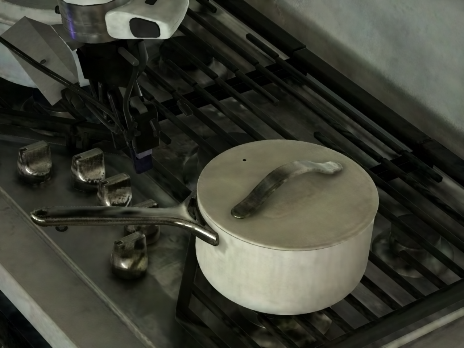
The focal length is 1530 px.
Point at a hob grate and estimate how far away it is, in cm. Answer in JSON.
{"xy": [46, 124], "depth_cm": 200.2}
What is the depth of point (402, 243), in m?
1.883
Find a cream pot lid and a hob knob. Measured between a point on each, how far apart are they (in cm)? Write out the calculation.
Cream pot lid: pixel (303, 195), depth ~ 170.4 cm
Hob knob: pixel (132, 251), depth ~ 180.2 cm
Difference across the image ~ 20.8 cm
Depth difference = 180.2 - 170.4 = 9.8 cm
Total distance = sqrt(difference across the image**2 + depth difference**2) = sqrt(20.8**2 + 9.8**2) = 23.0 cm
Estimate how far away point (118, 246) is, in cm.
178.8
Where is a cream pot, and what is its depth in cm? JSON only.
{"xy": [265, 272], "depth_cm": 165.5}
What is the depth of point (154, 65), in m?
2.218
